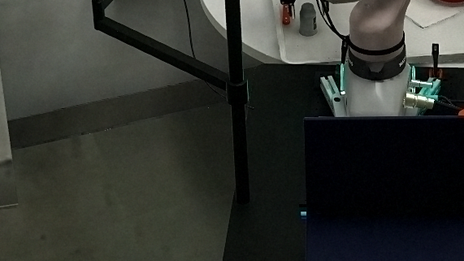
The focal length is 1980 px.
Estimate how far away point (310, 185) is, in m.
3.637
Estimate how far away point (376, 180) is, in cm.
362.4
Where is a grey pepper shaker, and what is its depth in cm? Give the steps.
Location: (305, 23)
Opposite edges: (308, 2), (308, 36)
Size in pixels = 36 - 2 = 34 px
Real size ~ 7.9 cm
Distance = focal length * real size / size in pixels = 1980 * 7.9 / 34 = 460.1 cm
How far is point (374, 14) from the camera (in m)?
3.966
